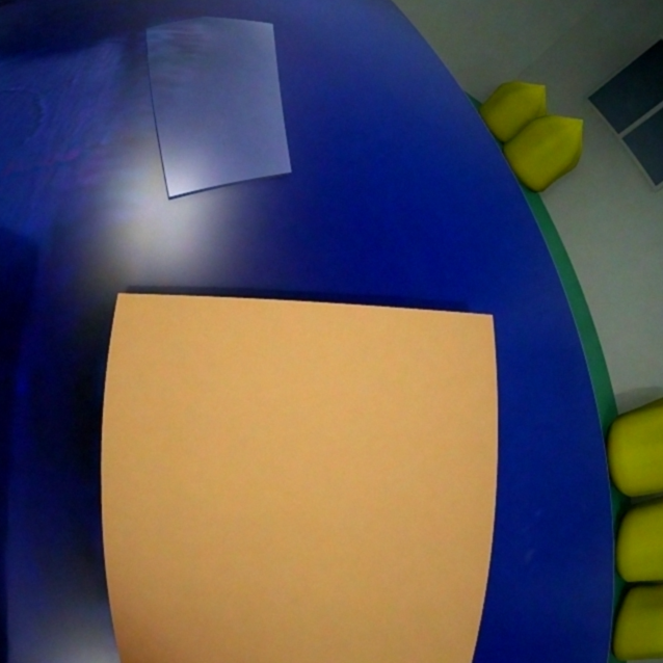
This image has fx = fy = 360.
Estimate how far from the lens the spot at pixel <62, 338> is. about 129 mm
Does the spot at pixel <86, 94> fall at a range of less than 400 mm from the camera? yep
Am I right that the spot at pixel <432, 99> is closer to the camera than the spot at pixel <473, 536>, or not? nope
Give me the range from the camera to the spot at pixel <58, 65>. about 171 mm
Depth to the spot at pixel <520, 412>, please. about 269 mm
